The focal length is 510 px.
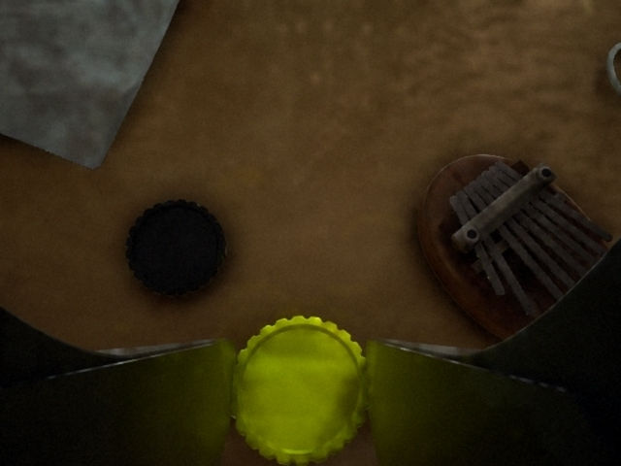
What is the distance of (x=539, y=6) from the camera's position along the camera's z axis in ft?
0.693

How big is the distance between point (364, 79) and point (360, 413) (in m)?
0.131

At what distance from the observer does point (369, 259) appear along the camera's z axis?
0.578ft

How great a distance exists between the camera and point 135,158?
18.2cm

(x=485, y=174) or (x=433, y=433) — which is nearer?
(x=433, y=433)

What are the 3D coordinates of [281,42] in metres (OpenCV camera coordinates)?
(-0.011, -0.075, 0.199)

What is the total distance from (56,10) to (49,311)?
11.2cm

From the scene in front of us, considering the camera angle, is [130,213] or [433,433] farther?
[130,213]

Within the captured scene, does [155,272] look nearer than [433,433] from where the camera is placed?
No

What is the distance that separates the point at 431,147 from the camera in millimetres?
190

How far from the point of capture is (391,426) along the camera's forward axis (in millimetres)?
88

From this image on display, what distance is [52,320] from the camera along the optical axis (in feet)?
0.539

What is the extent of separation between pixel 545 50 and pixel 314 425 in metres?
0.176

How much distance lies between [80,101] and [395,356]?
0.155 meters

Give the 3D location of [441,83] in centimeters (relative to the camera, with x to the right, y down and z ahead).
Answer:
(5.1, -5.9, 19.8)

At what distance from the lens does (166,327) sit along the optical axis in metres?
0.166

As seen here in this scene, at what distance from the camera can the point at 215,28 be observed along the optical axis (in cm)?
19.9
